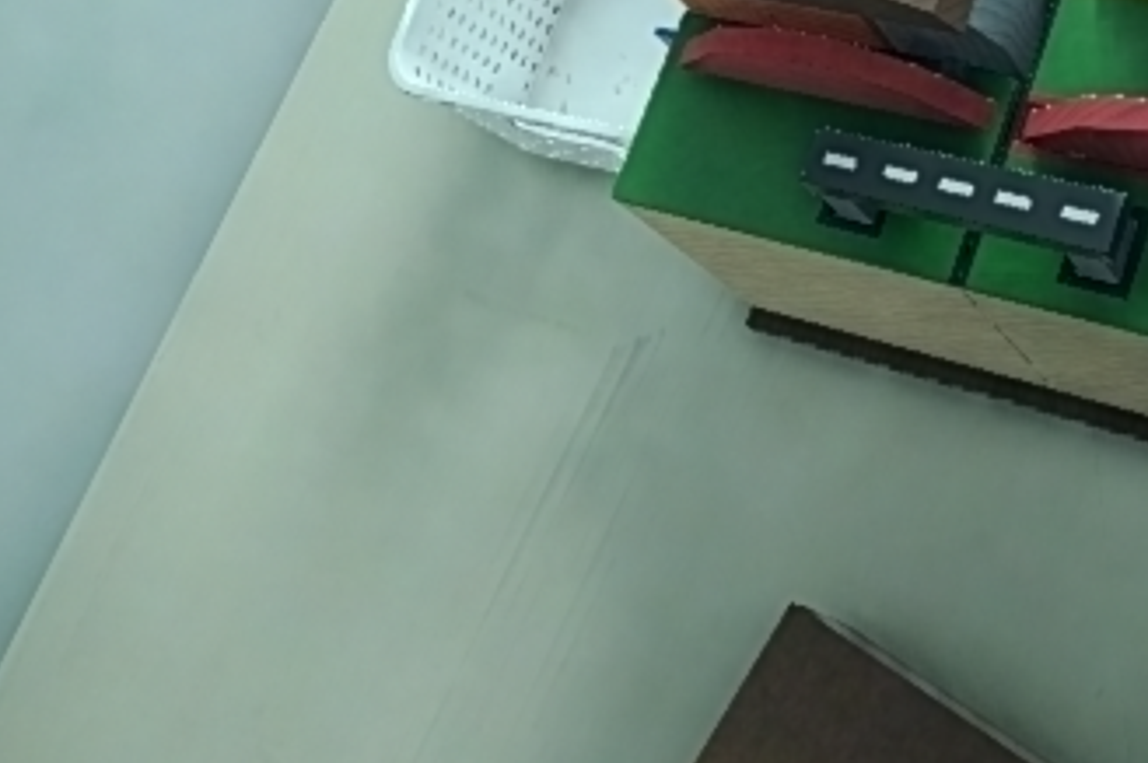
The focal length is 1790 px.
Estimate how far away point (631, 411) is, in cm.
71.0
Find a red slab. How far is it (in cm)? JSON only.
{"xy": [1097, 120], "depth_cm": 51.2}
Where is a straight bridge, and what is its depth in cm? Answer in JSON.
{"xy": [869, 176], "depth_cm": 53.1}
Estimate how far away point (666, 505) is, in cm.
68.9
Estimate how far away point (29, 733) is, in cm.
76.5
